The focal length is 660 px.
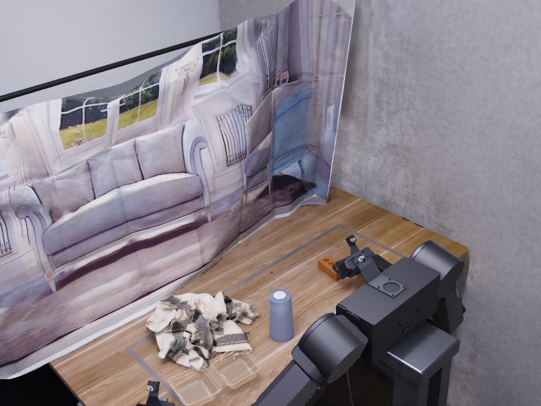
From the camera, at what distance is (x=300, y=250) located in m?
2.609

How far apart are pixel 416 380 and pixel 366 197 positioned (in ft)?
4.843

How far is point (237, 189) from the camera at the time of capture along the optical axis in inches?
96.82

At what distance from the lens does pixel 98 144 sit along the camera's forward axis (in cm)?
207.1

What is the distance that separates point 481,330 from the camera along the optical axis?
2677 millimetres

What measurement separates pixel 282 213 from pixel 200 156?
62.0 cm

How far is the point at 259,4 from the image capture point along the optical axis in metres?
2.995

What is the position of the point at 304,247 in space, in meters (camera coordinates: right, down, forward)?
(0.136, 0.178, 2.624)

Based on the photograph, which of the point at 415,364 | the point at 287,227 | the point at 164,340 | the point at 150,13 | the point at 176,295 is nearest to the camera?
the point at 415,364

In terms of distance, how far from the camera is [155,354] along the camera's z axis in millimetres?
2145

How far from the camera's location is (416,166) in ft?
8.631

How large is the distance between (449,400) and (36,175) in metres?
2.057

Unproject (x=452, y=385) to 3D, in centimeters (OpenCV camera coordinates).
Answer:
(80.7, 81.1, 292.1)

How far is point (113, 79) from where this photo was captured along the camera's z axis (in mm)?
3000

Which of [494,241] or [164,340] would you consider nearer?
[164,340]

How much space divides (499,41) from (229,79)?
919mm

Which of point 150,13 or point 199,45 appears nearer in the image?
point 199,45
